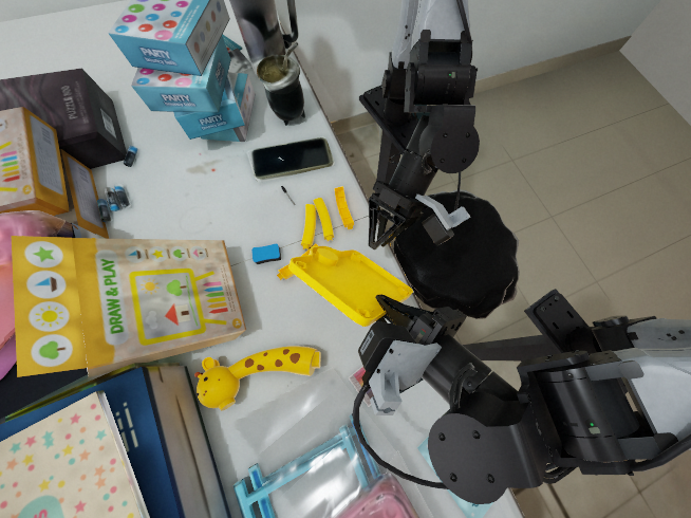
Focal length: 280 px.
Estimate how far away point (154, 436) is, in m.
0.351
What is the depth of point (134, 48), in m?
0.438
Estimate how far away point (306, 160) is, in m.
0.611
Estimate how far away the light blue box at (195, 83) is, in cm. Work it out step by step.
Actual size ≈ 15.7 cm
Opposite edges: (144, 102), (228, 71)
Size in the image = √((228 − 144)² + (102 − 71)²) = 90 px
Depth = focal length × actual size / size in the image = 280 × 15.7 / 90 = 48.8 cm
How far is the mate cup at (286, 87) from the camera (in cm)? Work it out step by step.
Actual size ≈ 7.5 cm
Opposite edges: (266, 95), (300, 82)
Size in the image = √((300 − 266)² + (95 − 82)²) = 36 px
Depth = focal length × actual size / size in the image = 280 × 7.5 / 36 = 58.3 cm
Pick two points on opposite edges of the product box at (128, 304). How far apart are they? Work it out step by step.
Actual size ≈ 17.7 cm
Opposite edges: (128, 239), (128, 364)
Size in the image = 364 − 239 = 125 px
